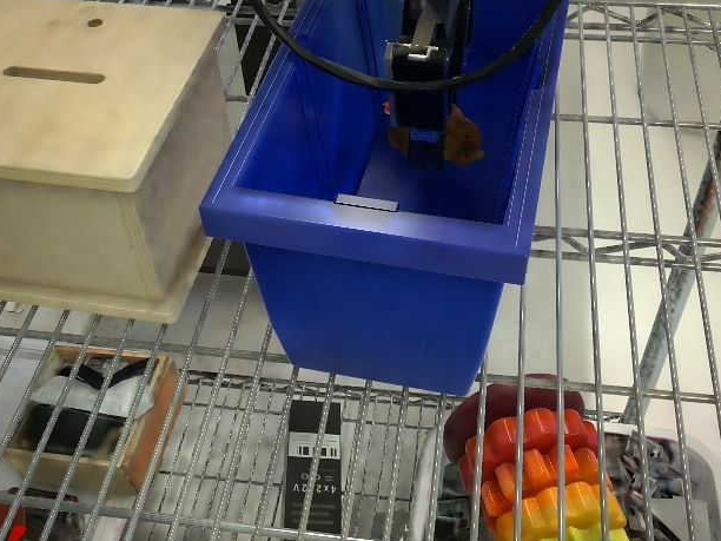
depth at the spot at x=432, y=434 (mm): 965
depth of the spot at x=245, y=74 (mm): 1137
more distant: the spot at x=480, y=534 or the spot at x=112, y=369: spot at x=480, y=534
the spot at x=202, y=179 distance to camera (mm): 532
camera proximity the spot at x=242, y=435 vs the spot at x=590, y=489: spot at x=242, y=435
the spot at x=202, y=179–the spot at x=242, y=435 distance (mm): 166
